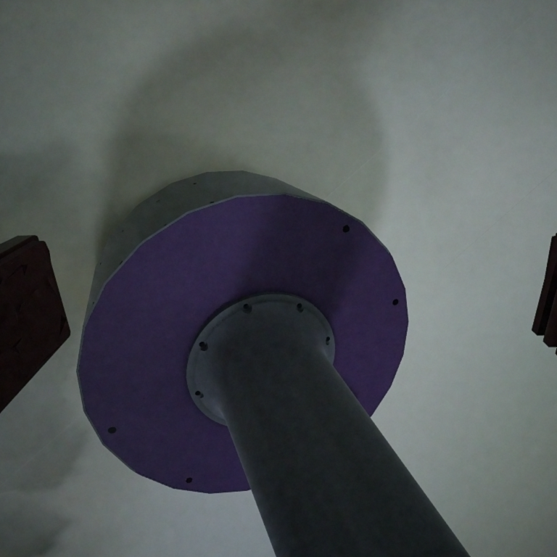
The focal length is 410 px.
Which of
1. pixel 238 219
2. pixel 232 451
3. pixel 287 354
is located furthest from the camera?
pixel 232 451

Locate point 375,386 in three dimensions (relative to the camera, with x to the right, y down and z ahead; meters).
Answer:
(0.185, 0.206, 0.791)

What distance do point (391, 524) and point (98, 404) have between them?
0.46 meters

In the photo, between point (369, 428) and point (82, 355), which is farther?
point (82, 355)

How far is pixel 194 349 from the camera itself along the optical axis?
627 millimetres

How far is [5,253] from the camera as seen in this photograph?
0.07m

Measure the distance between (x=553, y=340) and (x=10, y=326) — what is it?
9.4 cm

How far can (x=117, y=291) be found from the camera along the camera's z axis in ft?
1.86

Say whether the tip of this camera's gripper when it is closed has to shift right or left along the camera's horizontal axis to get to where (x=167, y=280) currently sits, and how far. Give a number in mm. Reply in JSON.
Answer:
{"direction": "left", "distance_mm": 161}

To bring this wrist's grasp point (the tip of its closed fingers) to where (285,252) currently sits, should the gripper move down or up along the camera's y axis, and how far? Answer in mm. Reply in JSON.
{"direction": "up", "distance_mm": 41}

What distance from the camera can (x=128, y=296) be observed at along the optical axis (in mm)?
575

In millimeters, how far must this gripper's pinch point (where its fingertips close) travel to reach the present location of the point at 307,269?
573

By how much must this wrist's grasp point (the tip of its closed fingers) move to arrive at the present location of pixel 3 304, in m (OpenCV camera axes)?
(-0.047, 0.003, -0.014)

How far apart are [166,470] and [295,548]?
412 millimetres

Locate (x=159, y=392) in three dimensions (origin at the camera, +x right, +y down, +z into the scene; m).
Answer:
(-0.186, 0.178, 0.646)

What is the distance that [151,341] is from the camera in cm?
61.0

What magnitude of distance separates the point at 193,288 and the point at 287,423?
0.814 feet

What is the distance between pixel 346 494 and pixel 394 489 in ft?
0.15

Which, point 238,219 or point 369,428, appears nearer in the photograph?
point 369,428

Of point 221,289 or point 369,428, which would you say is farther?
point 221,289

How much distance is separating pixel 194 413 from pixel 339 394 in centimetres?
29.7

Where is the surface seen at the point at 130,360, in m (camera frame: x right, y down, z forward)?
(-0.219, 0.122, 0.611)

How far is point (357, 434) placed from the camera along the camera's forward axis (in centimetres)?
42.7

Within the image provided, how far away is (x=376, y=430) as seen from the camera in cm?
45.7

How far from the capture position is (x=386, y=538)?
324 millimetres

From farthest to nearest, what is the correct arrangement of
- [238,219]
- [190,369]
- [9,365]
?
[190,369]
[238,219]
[9,365]

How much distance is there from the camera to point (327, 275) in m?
0.67
